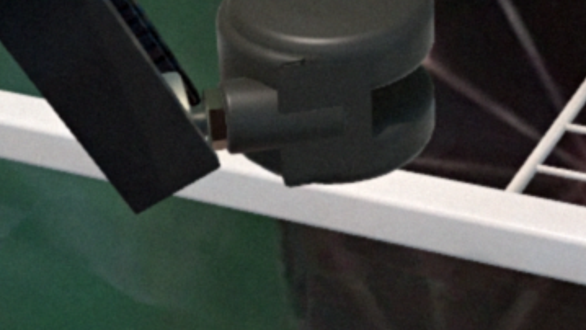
Relative to the camera, is the spot at column 61, row 164 farther off than the black caster wheel located at column 322, row 121? yes
How far back from the lens is the spot at column 139, row 102? (Unit: mm) 404mm
Estimate depth: the spot at column 498, row 198. (Unit: mm) 548mm
Estimate how far from the lens the spot at column 387, row 46 is. (Unit: mm) 423mm
need distance the spot at column 61, row 164 to the black caster wheel located at column 322, row 121
(Unit: mm) 201mm
Please estimate how far the spot at column 498, row 198 lies from the spot at column 139, row 102. (Unit: mm) 175mm
